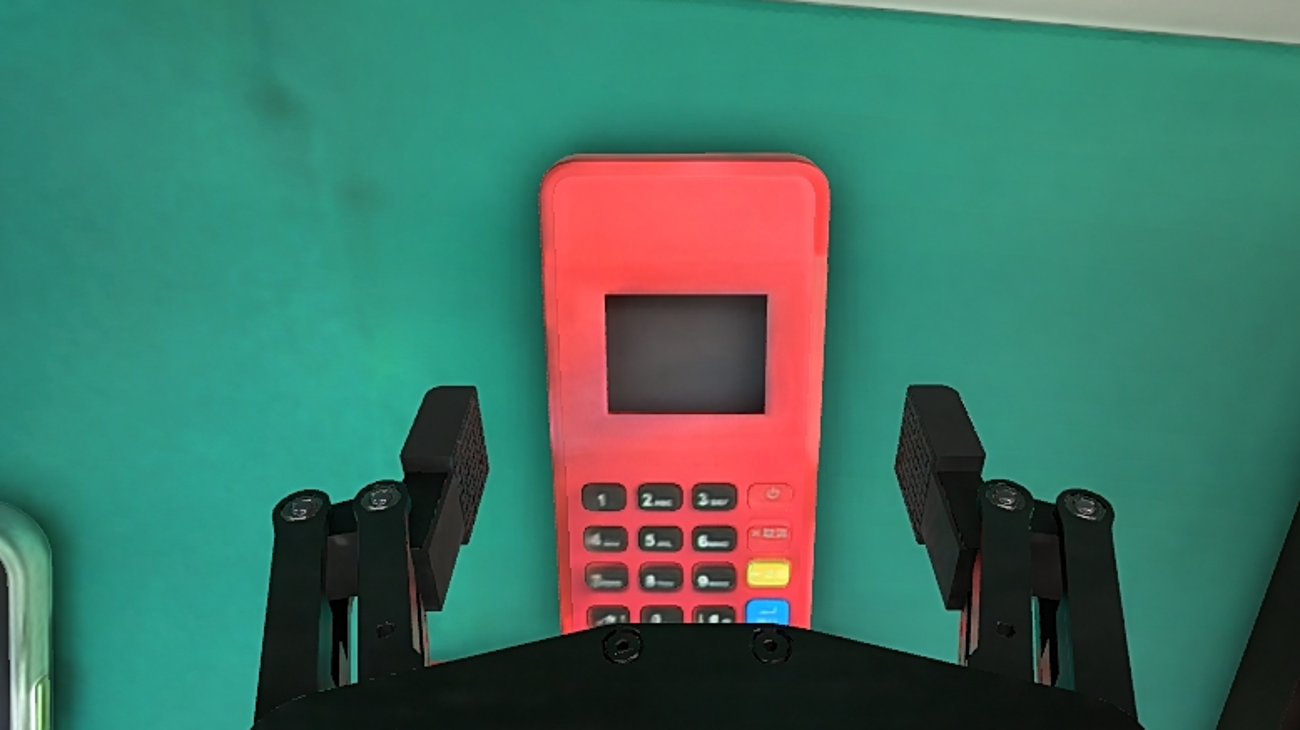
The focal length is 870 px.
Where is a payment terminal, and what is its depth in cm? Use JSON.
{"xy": [690, 319], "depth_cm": 19.6}
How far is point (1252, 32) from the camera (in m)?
0.18
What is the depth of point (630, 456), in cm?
20.1
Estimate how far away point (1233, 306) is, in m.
0.21
